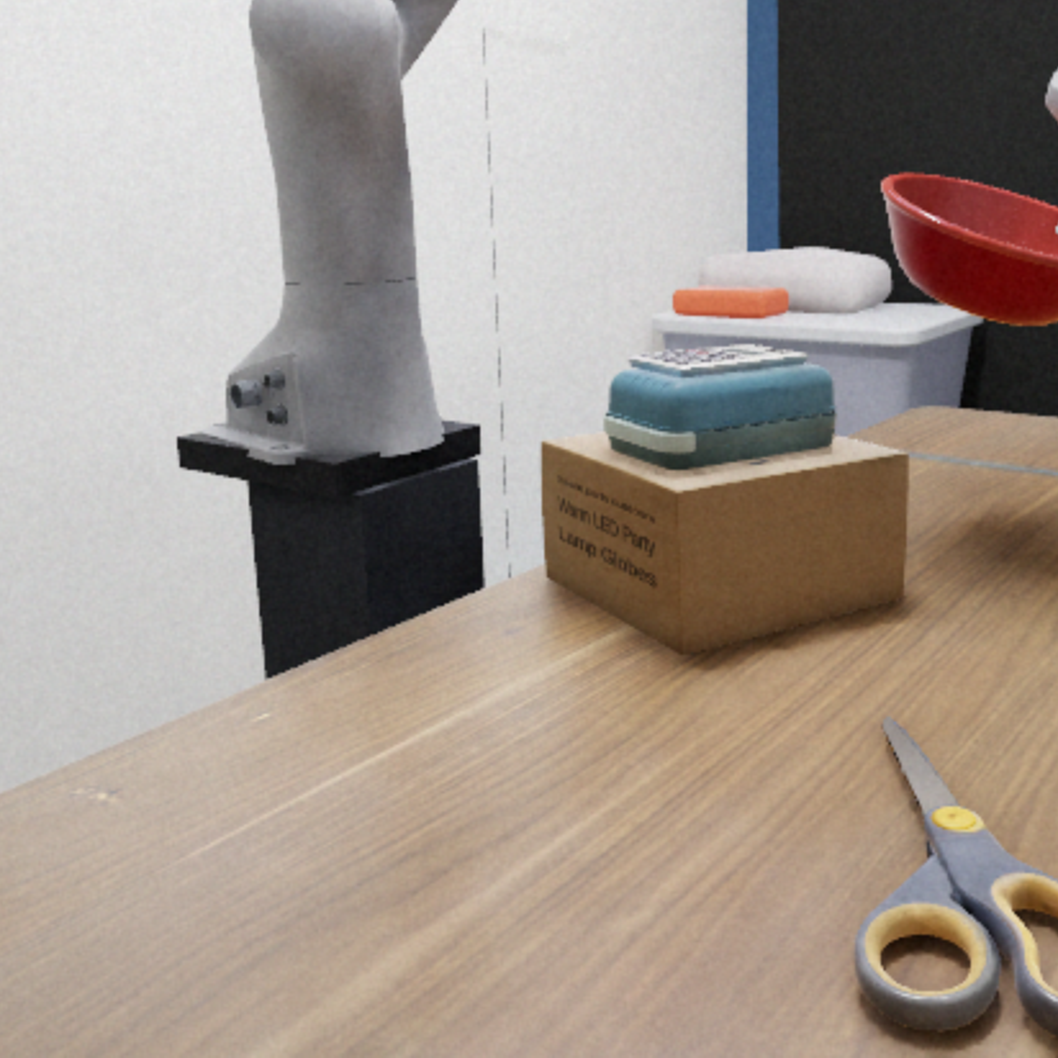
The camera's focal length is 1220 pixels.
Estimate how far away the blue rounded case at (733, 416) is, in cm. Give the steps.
Actual span ≈ 13.1 cm
Opposite edges: (603, 422), (836, 412)
Apparent span = √((836 - 603)² + (422 - 412)²) = 233 px
Depth = focal length × actual span / apparent span = 1220 × 13.1 / 233 = 68.6 cm
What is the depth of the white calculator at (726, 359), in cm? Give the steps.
Actual span ≈ 9.2 cm
Opposite edges: (637, 367), (801, 354)
Apparent span = √((801 - 637)² + (367 - 354)²) = 165 px
Depth = focal length × actual span / apparent span = 1220 × 9.2 / 165 = 68.0 cm
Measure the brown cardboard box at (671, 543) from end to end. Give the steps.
Actual span ≈ 20.9 cm
Opposite edges: (544, 542), (905, 546)
Apparent span = √((905 - 544)² + (546 - 542)²) = 361 px
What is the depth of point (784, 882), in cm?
42.3
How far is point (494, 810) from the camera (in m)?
0.48
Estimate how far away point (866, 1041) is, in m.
0.34
